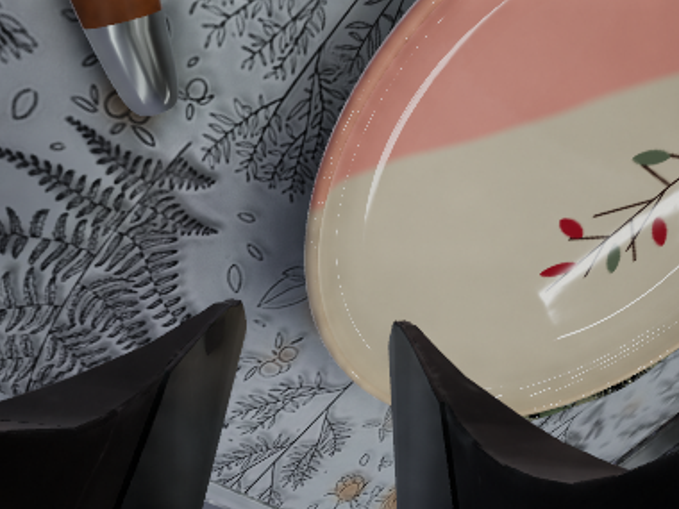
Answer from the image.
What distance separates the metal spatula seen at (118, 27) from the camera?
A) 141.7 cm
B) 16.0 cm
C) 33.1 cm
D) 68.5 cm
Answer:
B) 16.0 cm
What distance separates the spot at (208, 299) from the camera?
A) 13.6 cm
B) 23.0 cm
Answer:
B) 23.0 cm
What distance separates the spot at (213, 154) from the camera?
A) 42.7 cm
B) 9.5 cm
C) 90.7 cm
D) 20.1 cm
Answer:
D) 20.1 cm
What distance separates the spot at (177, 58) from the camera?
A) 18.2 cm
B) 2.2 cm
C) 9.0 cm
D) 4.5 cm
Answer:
A) 18.2 cm
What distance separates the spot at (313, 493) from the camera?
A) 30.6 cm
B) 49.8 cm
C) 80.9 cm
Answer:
A) 30.6 cm
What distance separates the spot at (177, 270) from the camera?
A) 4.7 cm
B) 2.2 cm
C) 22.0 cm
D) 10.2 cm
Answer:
C) 22.0 cm
